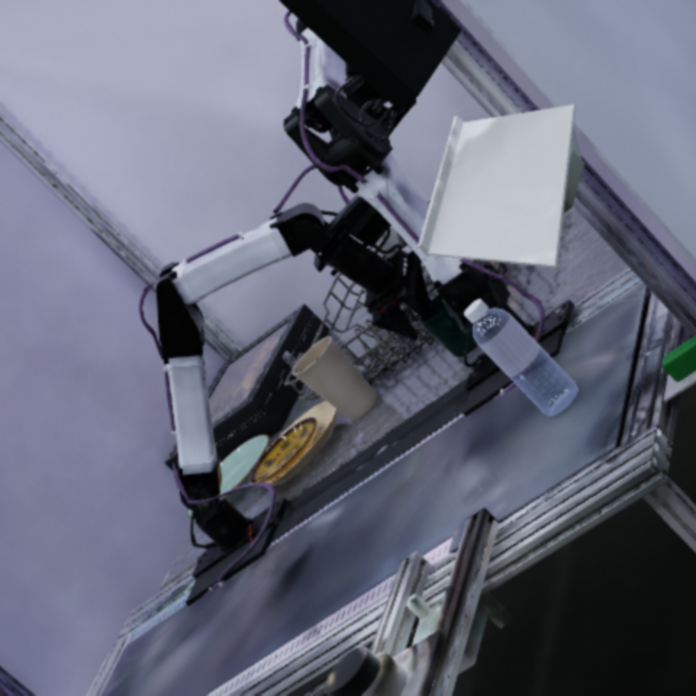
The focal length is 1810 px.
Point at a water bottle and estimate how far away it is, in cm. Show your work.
Pixel: (492, 331)
Edges: (470, 304), (566, 406)
Apparent size = sqrt((566 - 470)**2 + (406 - 304)**2) = 140 px
True size ~ 18.4 cm
Depth = focal length * true size / apparent size = 1810 * 18.4 / 140 = 237.9 cm
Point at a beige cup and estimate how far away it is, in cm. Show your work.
Pixel: (326, 367)
Edges: (307, 351), (368, 411)
Apparent size = sqrt((368 - 307)**2 + (411 - 351)**2) = 86 px
True size ~ 14.7 cm
Depth = focal length * true size / apparent size = 1810 * 14.7 / 86 = 309.4 cm
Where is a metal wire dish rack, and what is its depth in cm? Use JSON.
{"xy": [405, 308], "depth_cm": 294.8}
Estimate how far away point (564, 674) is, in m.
3.56
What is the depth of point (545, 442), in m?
2.32
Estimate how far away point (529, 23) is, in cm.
225.2
